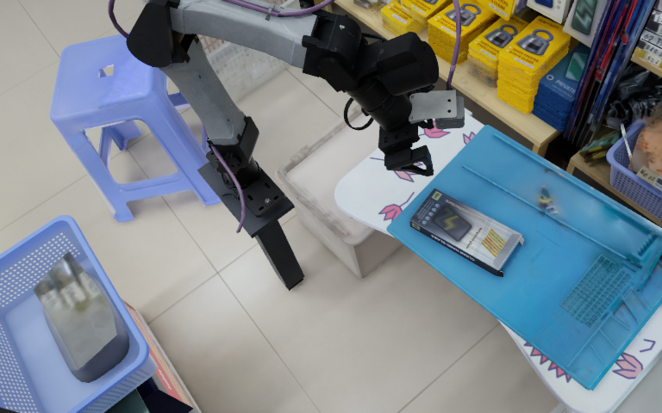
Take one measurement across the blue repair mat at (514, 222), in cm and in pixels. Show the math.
True size ≈ 42.7 cm
Endpoints: (444, 166), (644, 325)
Size in pixels = √((644 − 444)² + (325 − 166)²) = 256 px
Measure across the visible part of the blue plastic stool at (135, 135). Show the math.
True size ≈ 47.4 cm
Endpoints: (76, 43), (172, 193)
Size in pixels = √((172 − 76)² + (193 − 43)²) = 178 px
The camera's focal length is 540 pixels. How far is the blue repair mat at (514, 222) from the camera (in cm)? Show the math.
Distance from the camera = focal length × true size / size in pixels = 540 × 42.7 / 256 = 90.1 cm
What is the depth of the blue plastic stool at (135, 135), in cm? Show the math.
Distance from the camera = focal length × true size / size in pixels = 540 × 47.4 / 178 = 143.8 cm
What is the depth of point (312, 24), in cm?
69.5
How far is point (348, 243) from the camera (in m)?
1.250
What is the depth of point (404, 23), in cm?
163.2
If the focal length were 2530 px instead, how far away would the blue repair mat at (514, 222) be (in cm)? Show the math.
Distance from the camera = focal length × true size / size in pixels = 2530 × 42.7 / 256 = 422.0 cm
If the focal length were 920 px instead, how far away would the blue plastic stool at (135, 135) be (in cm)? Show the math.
Distance from the camera = focal length × true size / size in pixels = 920 × 47.4 / 178 = 245.0 cm
